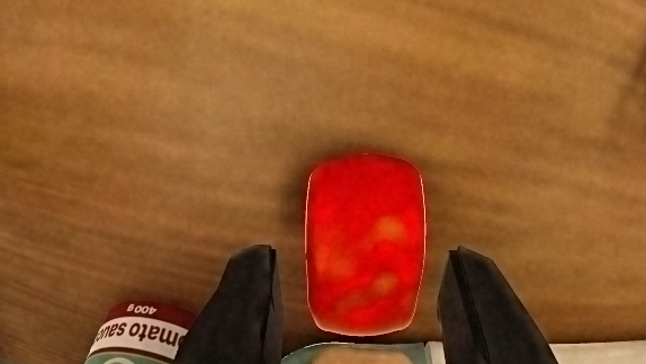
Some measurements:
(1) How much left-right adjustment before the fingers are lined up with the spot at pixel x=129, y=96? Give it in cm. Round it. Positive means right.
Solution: -6
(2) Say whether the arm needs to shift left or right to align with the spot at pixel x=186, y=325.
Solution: left
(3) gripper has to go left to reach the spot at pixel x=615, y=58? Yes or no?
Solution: No
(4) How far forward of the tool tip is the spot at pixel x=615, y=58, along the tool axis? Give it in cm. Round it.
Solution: 2
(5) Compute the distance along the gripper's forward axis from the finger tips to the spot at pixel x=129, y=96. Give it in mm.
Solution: 24
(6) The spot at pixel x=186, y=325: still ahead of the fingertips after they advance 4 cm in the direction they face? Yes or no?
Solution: No
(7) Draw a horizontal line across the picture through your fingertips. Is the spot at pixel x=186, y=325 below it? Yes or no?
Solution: Yes
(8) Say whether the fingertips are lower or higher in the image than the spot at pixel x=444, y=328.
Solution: Higher
